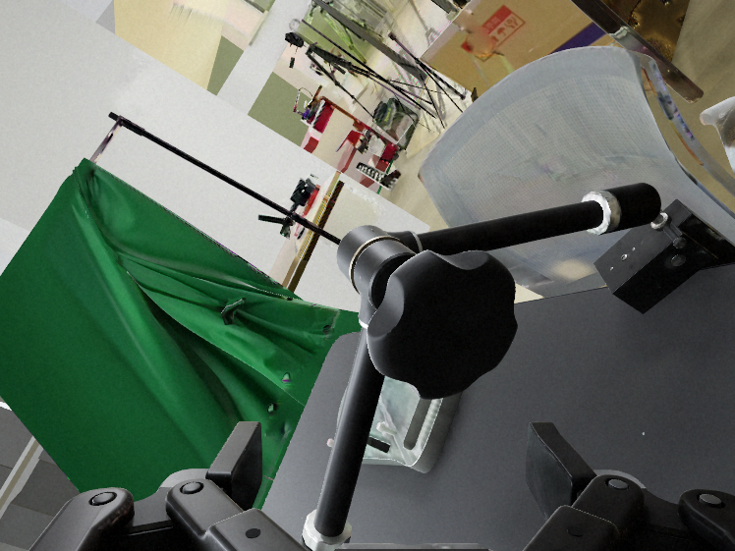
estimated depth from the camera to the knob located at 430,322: 214 mm
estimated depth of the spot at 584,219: 347 mm
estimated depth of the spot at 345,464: 303 mm
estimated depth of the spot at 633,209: 353 mm
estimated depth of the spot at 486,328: 227 mm
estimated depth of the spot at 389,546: 105 mm
